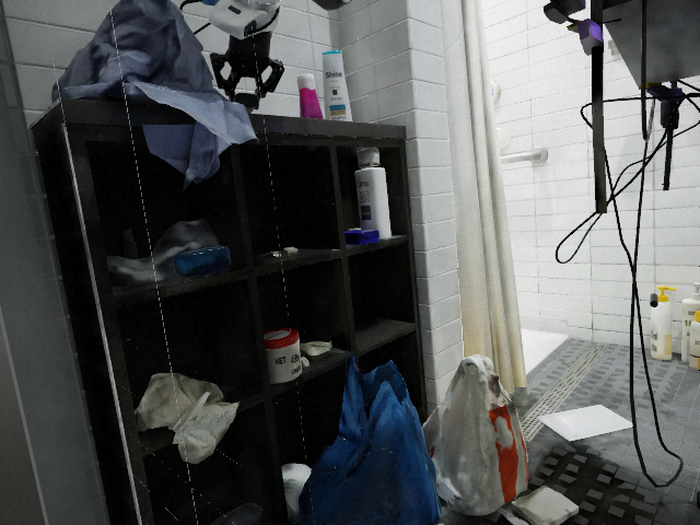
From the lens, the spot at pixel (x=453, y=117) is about 123.3 cm away.
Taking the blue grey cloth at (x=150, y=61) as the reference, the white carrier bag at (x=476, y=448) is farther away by 27.6 cm.
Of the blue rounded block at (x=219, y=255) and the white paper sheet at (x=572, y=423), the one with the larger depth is the white paper sheet.
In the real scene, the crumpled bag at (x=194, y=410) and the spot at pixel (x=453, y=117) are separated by 100.8 cm, point to point.
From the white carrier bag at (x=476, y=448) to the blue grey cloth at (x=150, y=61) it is 98.0 cm.
